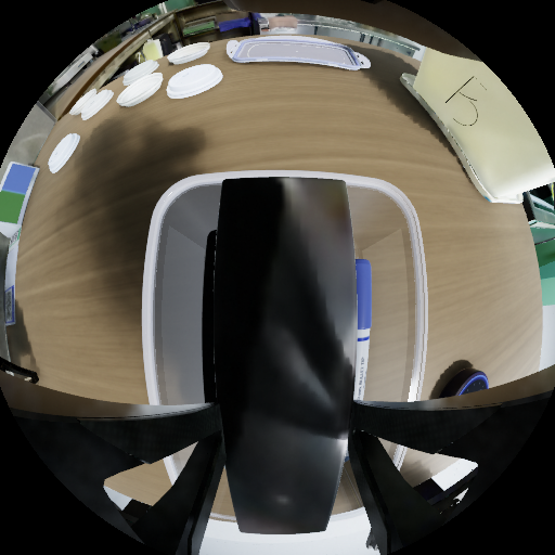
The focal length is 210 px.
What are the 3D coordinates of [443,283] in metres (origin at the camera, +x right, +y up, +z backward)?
(0.150, -0.005, -0.143)

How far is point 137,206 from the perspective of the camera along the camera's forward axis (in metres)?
0.152

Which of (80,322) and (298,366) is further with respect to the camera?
(80,322)

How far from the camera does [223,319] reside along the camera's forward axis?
62 millimetres

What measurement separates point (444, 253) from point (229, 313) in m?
0.194

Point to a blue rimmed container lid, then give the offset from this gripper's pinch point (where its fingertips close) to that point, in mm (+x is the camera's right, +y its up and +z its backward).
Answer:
(315, 51), offset (63, 440, -133)

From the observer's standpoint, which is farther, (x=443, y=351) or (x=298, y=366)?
(x=443, y=351)

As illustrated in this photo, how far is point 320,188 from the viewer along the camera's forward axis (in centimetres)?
6.9

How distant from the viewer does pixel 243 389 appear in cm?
5.9

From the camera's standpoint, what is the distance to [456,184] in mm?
158

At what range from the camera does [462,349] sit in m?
0.134

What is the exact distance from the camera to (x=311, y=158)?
0.157 m

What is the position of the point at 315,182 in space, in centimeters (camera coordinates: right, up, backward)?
(1.4, 3.5, -6.9)

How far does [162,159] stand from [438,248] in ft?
0.911

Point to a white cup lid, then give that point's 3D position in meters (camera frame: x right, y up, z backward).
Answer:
[186, 88], at (-0.114, 0.239, -0.163)

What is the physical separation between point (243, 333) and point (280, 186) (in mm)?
52

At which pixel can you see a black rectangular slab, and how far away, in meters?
(257, 350), 0.061 meters

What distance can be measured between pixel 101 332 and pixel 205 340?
12.9cm

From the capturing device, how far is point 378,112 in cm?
17.0

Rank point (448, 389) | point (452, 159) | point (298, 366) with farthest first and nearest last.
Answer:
point (452, 159) → point (448, 389) → point (298, 366)
